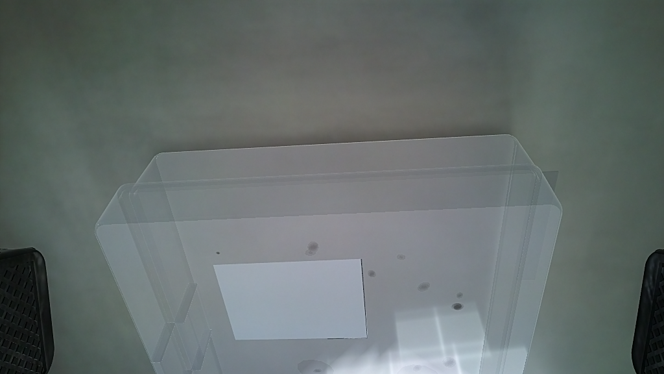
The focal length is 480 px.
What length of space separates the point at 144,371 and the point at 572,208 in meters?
0.146

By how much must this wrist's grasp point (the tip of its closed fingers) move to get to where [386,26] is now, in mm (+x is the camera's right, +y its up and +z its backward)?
(10, 53, -22)

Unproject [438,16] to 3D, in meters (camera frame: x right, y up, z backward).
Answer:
(0.022, 0.035, -0.100)

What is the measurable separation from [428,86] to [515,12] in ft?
0.075

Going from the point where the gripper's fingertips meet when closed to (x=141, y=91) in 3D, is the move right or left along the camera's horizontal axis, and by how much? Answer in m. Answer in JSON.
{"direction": "left", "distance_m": 0.045}

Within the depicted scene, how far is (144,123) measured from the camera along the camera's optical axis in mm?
115

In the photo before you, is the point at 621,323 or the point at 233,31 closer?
the point at 233,31

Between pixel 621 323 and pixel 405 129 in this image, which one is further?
pixel 621 323

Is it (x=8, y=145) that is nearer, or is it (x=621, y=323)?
(x=8, y=145)

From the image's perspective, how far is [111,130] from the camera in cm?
11.6

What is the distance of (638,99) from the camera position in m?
0.109

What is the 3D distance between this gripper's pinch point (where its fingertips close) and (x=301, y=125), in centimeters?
5.0

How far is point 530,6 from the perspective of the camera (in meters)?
0.098

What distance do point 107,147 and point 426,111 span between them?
0.078 meters

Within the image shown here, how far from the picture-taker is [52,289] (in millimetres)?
146

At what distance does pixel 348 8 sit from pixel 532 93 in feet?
0.150

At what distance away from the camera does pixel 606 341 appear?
0.506 feet

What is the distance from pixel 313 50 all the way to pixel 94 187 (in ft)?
0.223

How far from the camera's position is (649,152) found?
116 millimetres

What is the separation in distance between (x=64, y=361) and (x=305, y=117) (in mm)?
126

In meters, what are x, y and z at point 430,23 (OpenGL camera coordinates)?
(0.021, 0.034, -0.101)

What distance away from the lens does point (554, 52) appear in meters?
0.103

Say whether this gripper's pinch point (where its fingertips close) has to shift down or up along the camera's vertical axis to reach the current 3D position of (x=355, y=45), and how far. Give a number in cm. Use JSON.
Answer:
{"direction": "up", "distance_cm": 5.0}

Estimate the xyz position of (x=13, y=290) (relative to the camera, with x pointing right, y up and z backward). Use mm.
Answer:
(-47, -15, -71)

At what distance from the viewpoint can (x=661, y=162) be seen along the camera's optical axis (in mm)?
118
